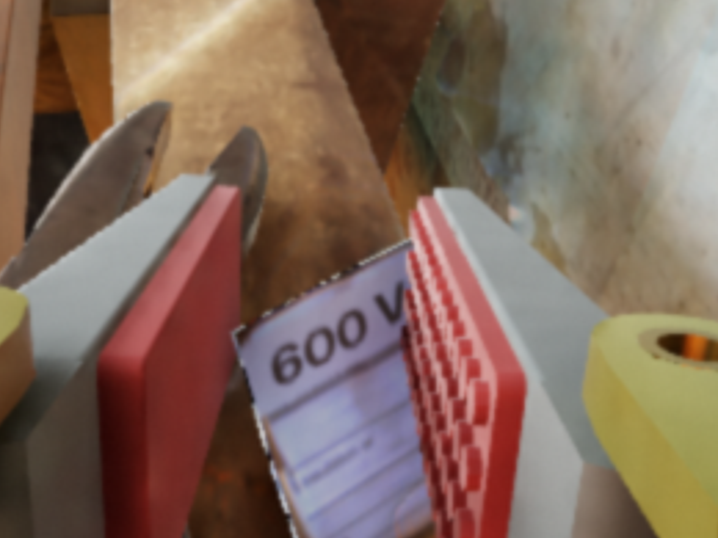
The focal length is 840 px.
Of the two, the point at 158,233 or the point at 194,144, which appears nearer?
the point at 158,233

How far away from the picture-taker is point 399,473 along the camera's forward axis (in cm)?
11.1

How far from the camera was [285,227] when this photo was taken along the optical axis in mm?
167

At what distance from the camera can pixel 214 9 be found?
0.231 metres

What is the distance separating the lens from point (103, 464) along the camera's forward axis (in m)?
0.054

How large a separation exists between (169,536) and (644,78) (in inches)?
13.05

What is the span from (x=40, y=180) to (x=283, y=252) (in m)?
0.272

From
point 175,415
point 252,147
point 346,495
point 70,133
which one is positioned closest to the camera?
point 175,415

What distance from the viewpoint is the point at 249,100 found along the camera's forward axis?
0.654ft

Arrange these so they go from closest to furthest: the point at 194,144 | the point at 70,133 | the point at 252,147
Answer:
the point at 252,147 → the point at 194,144 → the point at 70,133

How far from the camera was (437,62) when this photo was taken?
0.611 metres

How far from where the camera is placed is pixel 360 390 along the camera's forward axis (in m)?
0.109

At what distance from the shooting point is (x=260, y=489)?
0.123 meters

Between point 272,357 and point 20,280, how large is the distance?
0.140 feet

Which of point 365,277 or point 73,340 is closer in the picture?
point 73,340

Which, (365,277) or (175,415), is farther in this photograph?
(365,277)

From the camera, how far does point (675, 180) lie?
1.100ft

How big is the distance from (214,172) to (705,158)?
22.9 cm

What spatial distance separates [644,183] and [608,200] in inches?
1.24

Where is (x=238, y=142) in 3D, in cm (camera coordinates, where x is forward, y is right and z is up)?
(15.7, -2.2, 2.3)

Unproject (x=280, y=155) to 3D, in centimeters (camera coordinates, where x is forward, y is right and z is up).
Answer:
(18.4, -1.7, 2.5)

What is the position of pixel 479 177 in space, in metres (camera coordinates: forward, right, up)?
(0.550, 0.078, 0.059)

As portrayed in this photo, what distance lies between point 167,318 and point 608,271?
0.358 m
